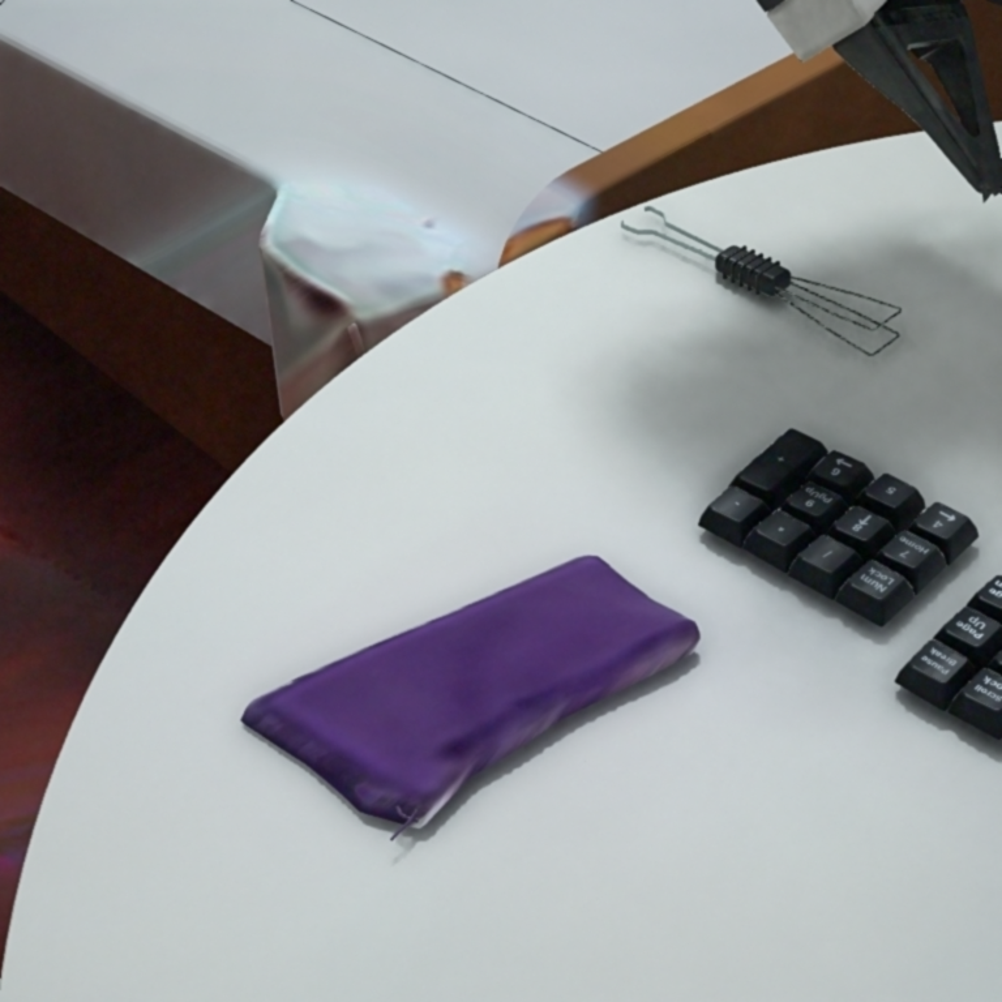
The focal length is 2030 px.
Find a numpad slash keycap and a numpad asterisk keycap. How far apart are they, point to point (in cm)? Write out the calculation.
Numpad slash keycap: pixel (818, 573), depth ≈ 63.2 cm
Numpad asterisk keycap: pixel (773, 548), depth ≈ 64.2 cm
Gap across the image ≈ 1.5 cm
Depth gap = 64.2 - 63.2 = 1.0 cm
Total distance = √(gap across the image² + depth gap²) = √(1.5² + 1.0²) = 1.8 cm
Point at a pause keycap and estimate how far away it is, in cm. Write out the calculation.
Location: (942, 681)
Edge pixels: (922, 698), (951, 649)
Size in pixels = √((951 - 922)² + (698 - 649)²) = 57 px
Actual size ≈ 1.7 cm
Distance from the camera = focal length · actual size / size in pixels = 2030 · 1.7 / 57 = 60.5 cm
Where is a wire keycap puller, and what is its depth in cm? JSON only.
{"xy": [771, 273], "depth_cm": 75.4}
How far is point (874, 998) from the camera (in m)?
0.526
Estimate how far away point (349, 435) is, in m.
0.706
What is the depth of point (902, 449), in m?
0.691
